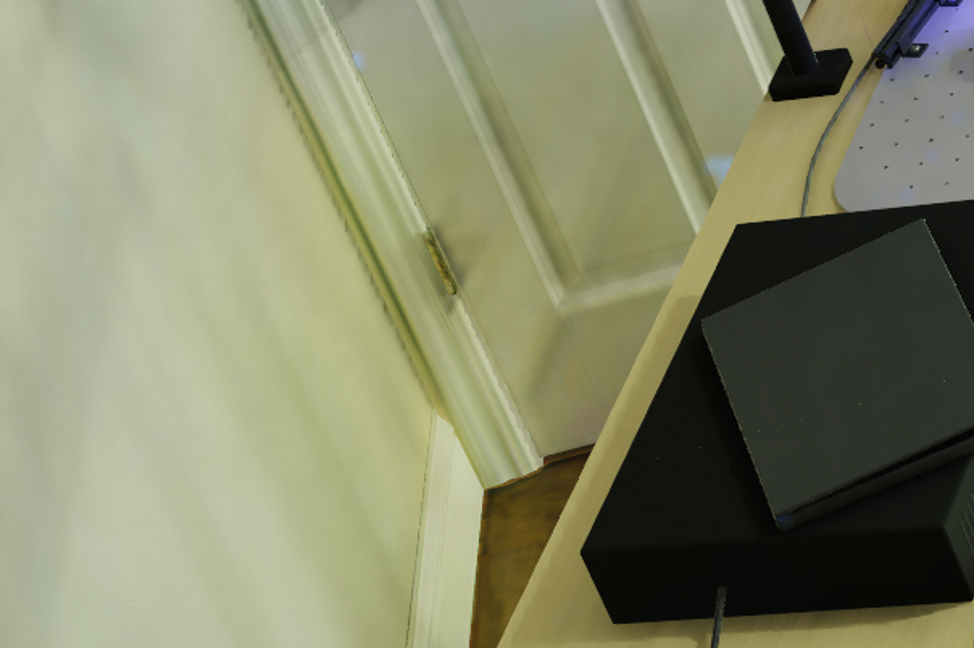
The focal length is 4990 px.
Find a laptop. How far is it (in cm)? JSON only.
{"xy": [795, 366], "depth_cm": 451.3}
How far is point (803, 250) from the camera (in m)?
4.708
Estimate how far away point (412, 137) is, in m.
6.014
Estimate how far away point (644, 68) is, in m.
5.955
